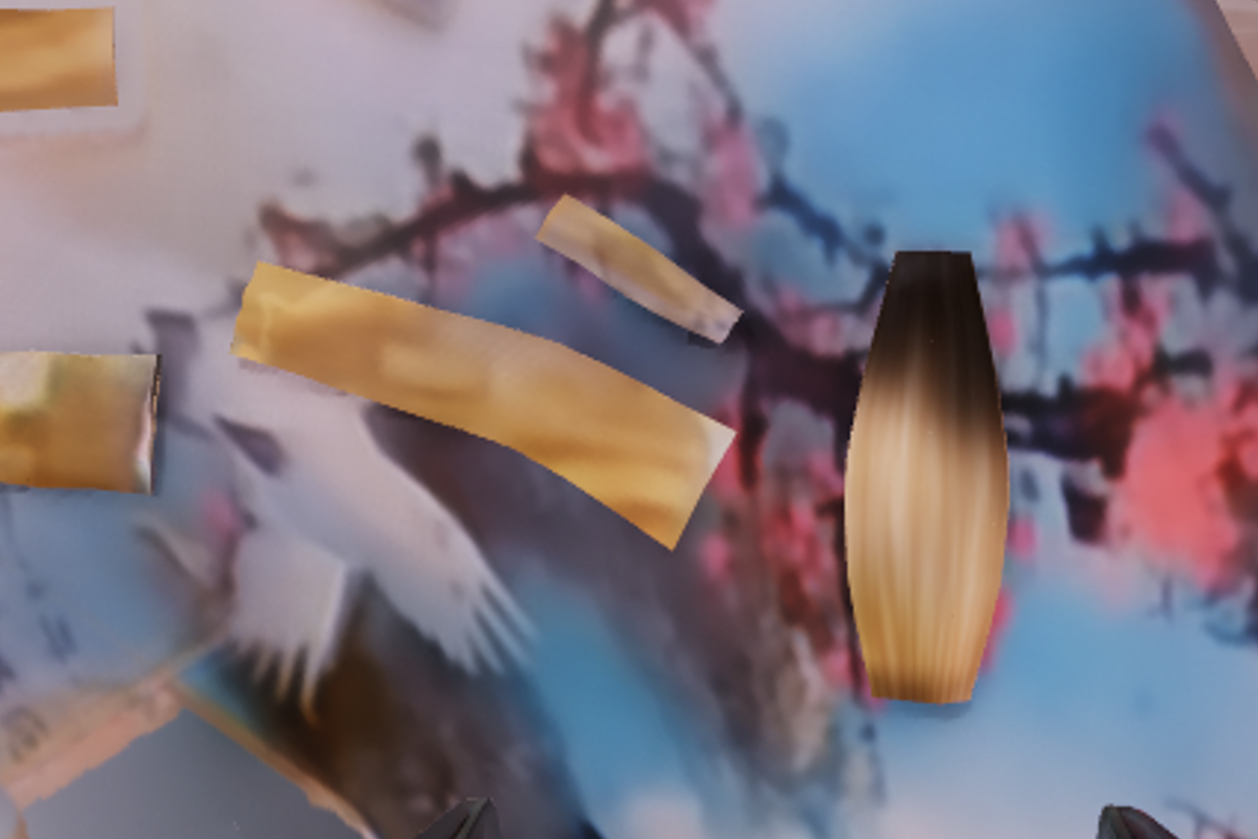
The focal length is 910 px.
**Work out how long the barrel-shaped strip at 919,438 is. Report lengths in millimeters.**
92

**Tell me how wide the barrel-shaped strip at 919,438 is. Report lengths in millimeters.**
33

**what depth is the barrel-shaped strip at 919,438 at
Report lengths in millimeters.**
184

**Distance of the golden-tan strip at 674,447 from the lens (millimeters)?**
188

